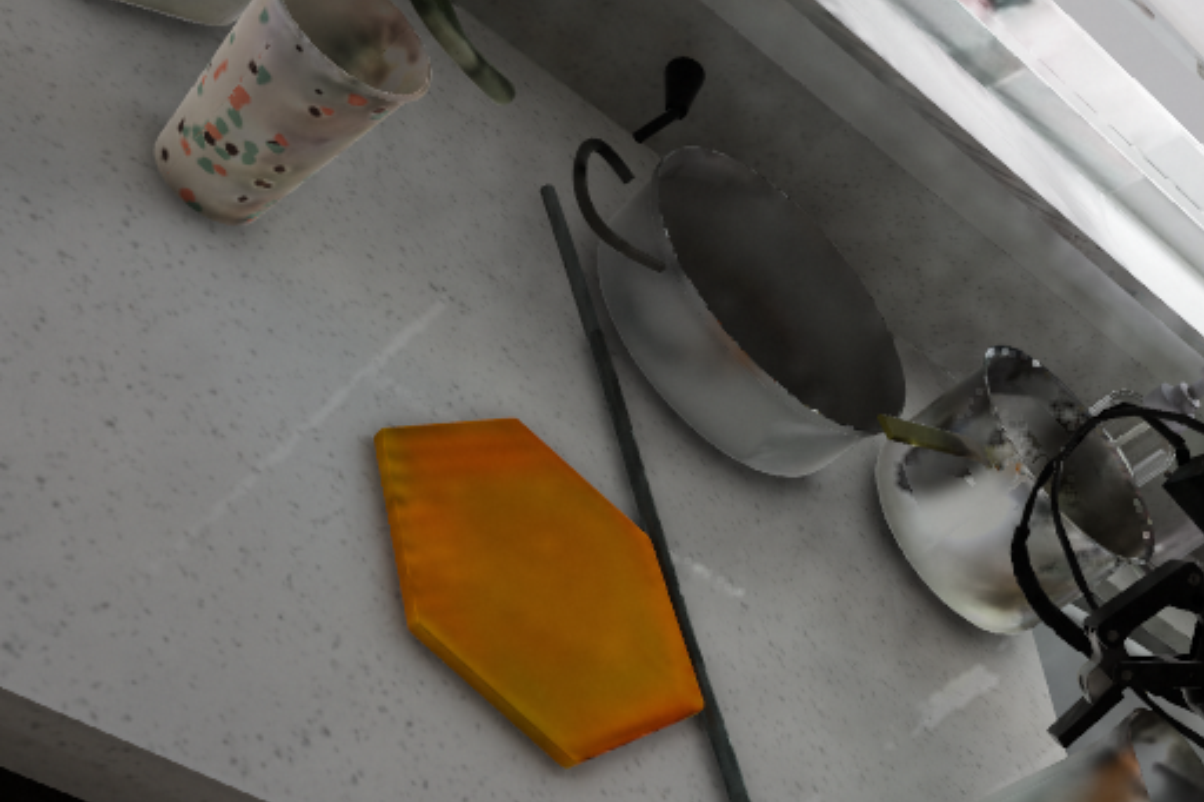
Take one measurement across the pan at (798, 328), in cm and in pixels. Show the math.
Real span ≈ 20.1 cm
Opposite edges: (648, 181), (843, 453)
Span in pixels = √((843 - 648)² + (453 - 181)²) = 335 px
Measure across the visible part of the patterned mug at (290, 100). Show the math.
Real span ≈ 7.2 cm
Opposite edges: (216, 52), (354, 141)
Span in pixels = √((354 - 216)² + (141 - 52)²) = 164 px
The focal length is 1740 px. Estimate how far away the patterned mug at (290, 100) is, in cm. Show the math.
Distance = focal length × real span / span in pixels = 1740 × 7.2 / 164 = 76.4 cm
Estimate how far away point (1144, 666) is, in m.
0.809
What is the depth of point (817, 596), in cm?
101.2
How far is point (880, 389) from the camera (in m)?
1.129
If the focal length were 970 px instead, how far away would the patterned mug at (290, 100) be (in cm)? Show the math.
Distance = focal length × real span / span in pixels = 970 × 7.2 / 164 = 42.6 cm
